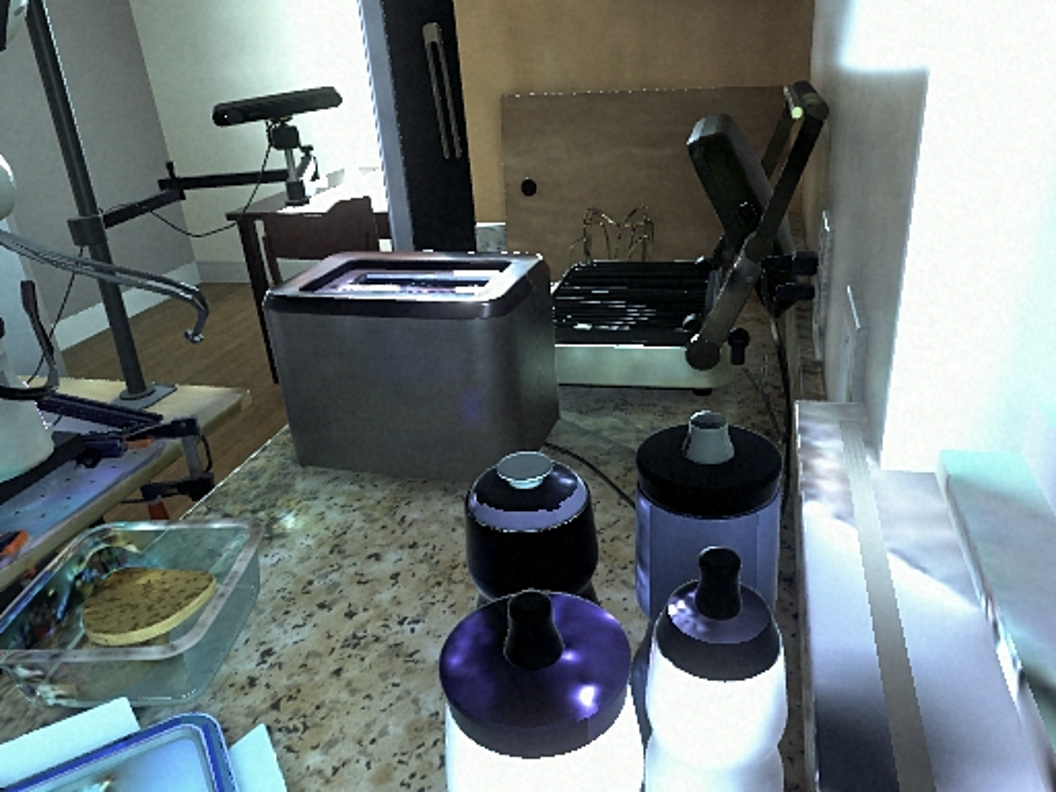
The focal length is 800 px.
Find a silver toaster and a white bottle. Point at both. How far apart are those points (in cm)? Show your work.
Silver toaster: pixel (355, 349), depth ≈ 77.4 cm
White bottle: pixel (741, 743), depth ≈ 31.0 cm
Gap in the image plane ≈ 30.6 cm
Depth gap = 77.4 − 31.0 = 46.4 cm
Straight-line distance = √(gap in the image plane² + depth gap²) = √(30.6² + 46.4²) = 55.6 cm
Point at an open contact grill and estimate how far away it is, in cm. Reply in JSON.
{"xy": [599, 318], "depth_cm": 98.5}
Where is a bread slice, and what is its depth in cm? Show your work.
Location: (116, 617)
Opposite edges: (85, 606), (200, 606)
Apparent size = 200 − 85 = 115 px
True size ≈ 9.0 cm
Distance = focal length × true size ÷ apparent size = 800 × 9.0 ÷ 115 = 62.6 cm
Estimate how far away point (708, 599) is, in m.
0.31
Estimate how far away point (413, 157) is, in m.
1.49
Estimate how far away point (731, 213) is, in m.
0.86
